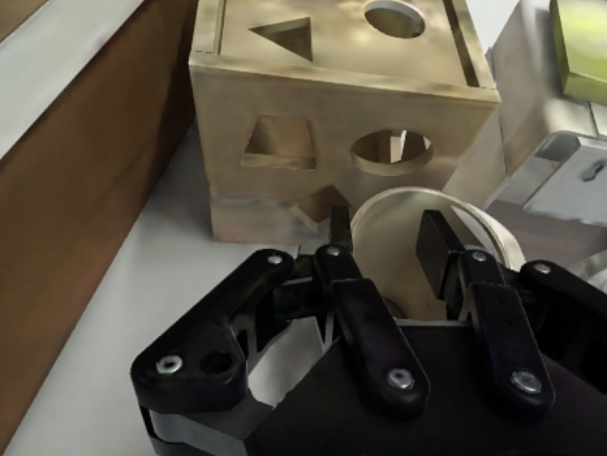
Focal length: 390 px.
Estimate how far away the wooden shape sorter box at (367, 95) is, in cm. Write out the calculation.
Real size ≈ 13.9 cm
Edges: (189, 68), (492, 115)
Apparent size = sqrt((492 - 189)^2 + (115 - 68)^2) = 307 px
Depth = focal length * real size / apparent size = 390 * 13.9 / 307 = 17.7 cm
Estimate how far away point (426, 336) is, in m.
0.098
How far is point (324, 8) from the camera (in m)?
0.202
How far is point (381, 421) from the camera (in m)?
0.076
